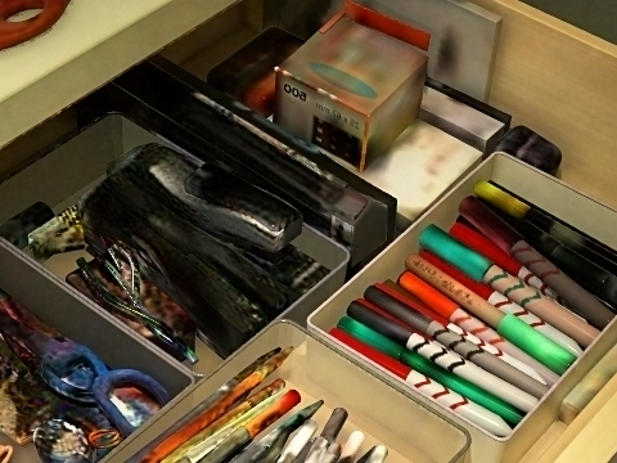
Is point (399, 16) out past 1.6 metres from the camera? nope
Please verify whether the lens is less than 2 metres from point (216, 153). yep
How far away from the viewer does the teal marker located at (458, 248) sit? Somewhere near 0.91 metres.
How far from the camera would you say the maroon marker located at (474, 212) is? Estimated at 0.95 metres.
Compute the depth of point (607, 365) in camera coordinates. Estimated at 0.89 metres.
